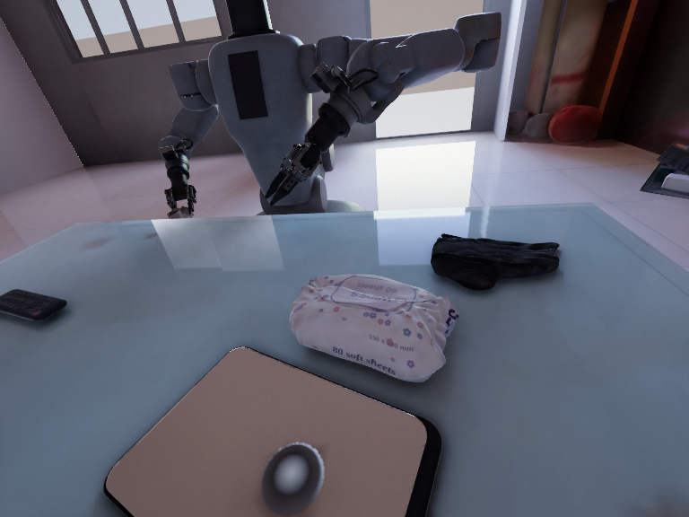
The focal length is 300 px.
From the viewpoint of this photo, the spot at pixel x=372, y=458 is 0.250 m away.
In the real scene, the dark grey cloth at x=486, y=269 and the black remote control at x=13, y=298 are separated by 0.771 m, point to point.
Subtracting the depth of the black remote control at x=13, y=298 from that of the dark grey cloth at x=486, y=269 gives -0.081 m.
